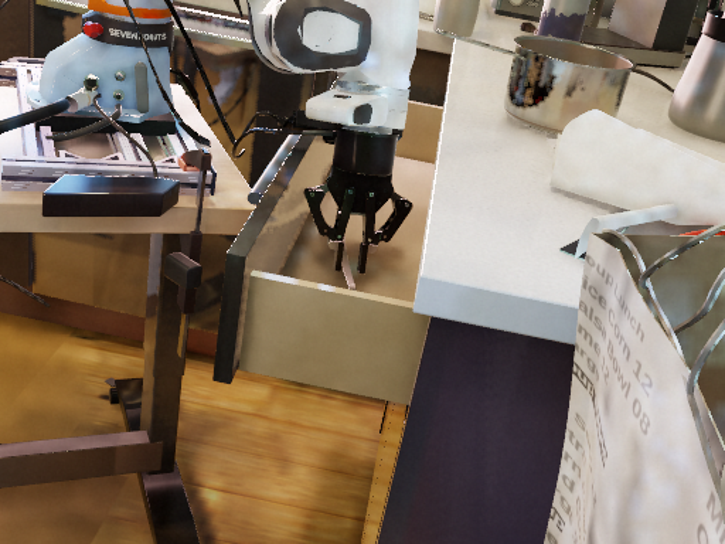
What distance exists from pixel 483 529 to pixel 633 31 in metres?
1.282

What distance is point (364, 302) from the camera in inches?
34.28

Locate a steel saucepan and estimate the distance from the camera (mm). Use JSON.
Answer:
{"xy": [564, 84], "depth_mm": 1195}

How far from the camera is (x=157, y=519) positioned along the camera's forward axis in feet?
5.403

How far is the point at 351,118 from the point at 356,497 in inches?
43.02

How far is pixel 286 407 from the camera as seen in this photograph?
83.92 inches

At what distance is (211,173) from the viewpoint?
127.2 centimetres

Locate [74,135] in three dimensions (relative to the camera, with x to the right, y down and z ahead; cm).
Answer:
(-41.4, -19.6, 128.7)

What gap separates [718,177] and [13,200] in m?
0.854

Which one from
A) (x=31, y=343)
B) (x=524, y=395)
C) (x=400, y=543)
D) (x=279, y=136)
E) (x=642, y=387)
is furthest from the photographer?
(x=31, y=343)

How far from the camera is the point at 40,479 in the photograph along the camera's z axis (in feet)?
5.438

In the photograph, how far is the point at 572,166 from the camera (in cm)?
100.5

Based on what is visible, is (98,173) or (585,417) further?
(98,173)

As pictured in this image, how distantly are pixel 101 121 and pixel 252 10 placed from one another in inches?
13.19

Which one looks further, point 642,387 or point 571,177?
point 571,177

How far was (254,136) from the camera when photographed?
1.931m

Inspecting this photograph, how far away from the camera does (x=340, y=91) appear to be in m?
1.050

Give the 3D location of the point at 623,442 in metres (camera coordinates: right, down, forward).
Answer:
(0.155, 0.101, 0.530)
